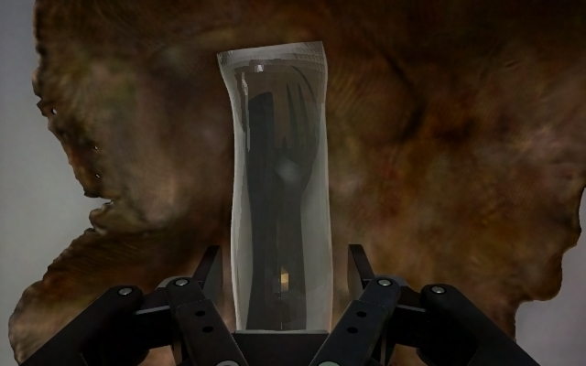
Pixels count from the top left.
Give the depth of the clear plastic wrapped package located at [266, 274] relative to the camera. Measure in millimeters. 167 millimeters, roughly.
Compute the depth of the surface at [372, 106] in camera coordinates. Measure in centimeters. Looks like 19.4 centimeters.
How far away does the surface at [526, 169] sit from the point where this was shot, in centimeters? About 17.9 centimeters from the camera.
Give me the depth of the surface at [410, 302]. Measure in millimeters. 146 millimeters, roughly.
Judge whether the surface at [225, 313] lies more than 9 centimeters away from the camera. Yes
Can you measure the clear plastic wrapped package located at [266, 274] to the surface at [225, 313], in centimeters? ~5.6 centimeters
